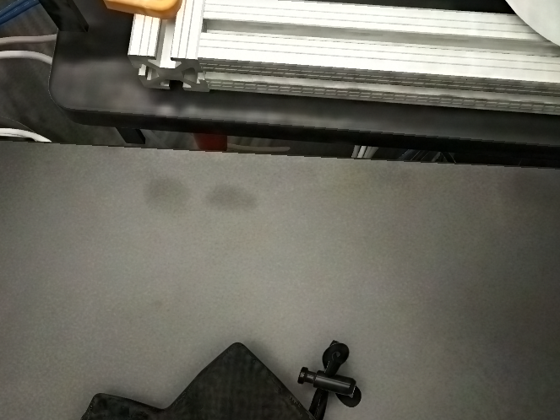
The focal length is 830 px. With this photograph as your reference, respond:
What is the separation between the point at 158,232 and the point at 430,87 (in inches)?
6.54

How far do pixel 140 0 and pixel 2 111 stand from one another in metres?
1.036

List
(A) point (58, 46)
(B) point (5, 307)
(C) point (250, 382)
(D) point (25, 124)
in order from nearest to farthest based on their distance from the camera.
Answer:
(C) point (250, 382) → (B) point (5, 307) → (A) point (58, 46) → (D) point (25, 124)

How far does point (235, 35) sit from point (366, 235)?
0.417 ft

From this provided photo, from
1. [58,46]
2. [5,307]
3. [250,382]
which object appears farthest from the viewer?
[58,46]

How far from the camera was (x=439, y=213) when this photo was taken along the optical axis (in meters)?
0.409

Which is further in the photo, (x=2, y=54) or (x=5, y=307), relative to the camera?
(x=2, y=54)

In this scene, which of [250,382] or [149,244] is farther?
[149,244]

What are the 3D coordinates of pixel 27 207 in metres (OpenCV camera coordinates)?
(-0.127, -0.001, 0.427)

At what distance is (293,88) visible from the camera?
462 millimetres

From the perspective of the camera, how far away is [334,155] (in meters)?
1.335

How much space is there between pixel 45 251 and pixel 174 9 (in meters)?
0.143

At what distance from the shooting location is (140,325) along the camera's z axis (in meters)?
0.403

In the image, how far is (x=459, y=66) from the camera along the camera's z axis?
1.398 ft

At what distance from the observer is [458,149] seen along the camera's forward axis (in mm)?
475

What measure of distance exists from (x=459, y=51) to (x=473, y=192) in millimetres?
74

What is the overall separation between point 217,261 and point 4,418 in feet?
0.413

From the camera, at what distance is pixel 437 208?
16.14 inches

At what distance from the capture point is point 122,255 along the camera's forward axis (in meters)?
0.415

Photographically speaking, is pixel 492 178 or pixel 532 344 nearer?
pixel 532 344

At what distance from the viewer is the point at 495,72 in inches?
16.67

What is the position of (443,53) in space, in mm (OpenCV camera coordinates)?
(84, -80, 429)

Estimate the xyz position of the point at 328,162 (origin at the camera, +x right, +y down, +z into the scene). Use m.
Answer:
(0.024, -0.024, 0.422)
